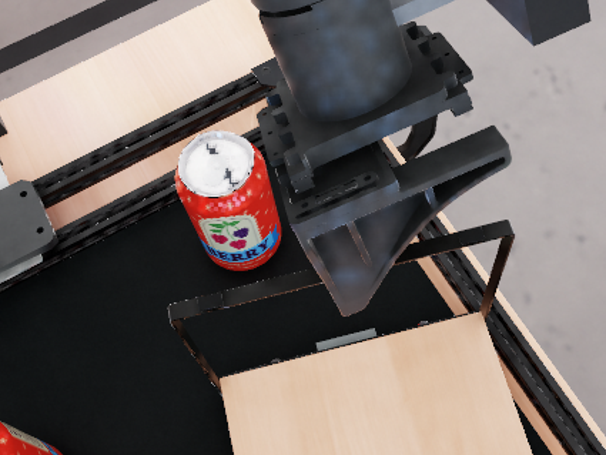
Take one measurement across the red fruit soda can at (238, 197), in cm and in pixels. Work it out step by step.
Physical size ≈ 6.4 cm
Edge pixels: (186, 211), (271, 189)
Size in pixels = √((271 − 186)² + (211 − 189)²) = 88 px
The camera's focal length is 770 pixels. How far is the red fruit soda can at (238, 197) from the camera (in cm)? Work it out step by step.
Depth = focal length × physical size ÷ size in pixels = 770 × 6.4 ÷ 88 = 56.0 cm
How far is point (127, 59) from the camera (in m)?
0.74
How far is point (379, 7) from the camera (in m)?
0.32
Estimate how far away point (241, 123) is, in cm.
69.7
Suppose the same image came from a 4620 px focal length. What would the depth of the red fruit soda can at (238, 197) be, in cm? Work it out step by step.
Depth = focal length × physical size ÷ size in pixels = 4620 × 6.4 ÷ 88 = 336.0 cm
